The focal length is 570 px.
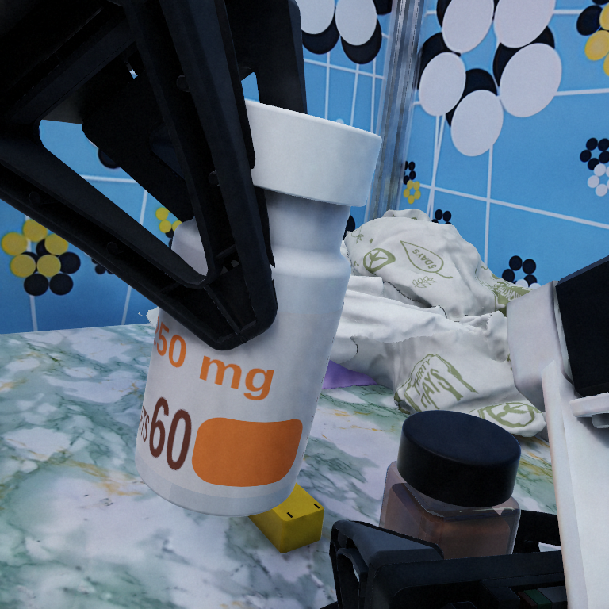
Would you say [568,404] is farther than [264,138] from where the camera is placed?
Yes

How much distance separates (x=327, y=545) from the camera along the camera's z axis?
0.338m

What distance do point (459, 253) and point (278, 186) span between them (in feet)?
1.717

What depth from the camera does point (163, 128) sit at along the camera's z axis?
0.521 feet

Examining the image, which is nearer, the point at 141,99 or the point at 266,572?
the point at 141,99

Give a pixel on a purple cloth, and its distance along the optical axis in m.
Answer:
(336, 378), 0.583 m

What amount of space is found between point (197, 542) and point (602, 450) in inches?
10.05

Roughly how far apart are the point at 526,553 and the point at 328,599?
0.176 meters

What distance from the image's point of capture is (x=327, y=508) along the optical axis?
1.227 ft

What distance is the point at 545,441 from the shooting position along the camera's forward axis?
0.505 m

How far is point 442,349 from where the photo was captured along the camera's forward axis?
0.510 m

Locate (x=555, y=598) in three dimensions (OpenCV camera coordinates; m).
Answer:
(0.058, 0.068, 0.134)

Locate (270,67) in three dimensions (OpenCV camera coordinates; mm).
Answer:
(-8, -59, 143)

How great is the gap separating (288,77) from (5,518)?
312 millimetres

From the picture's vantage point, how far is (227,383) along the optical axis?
119mm

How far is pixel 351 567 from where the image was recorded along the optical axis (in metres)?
0.203

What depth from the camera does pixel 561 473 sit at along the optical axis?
0.133 m

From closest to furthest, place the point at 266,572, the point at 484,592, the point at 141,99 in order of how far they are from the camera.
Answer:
the point at 484,592
the point at 141,99
the point at 266,572
